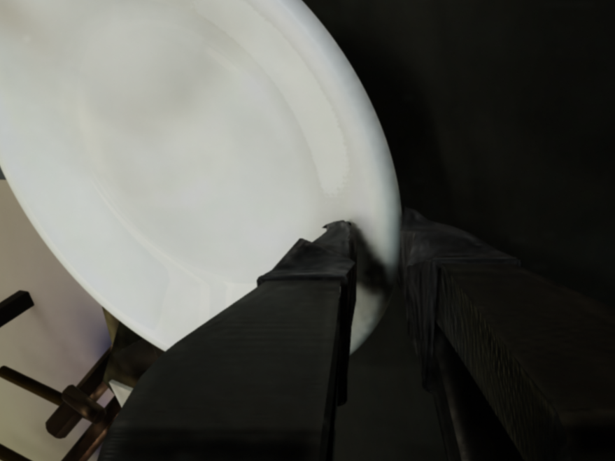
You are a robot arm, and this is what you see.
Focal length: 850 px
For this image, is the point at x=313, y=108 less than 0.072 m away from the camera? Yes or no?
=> no
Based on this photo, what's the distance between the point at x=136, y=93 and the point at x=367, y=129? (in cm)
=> 5.6 cm
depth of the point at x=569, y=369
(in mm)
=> 82 mm
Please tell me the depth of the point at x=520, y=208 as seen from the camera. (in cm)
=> 18.7 cm
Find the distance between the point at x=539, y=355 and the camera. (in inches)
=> 3.4 in
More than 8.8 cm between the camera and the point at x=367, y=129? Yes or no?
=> yes
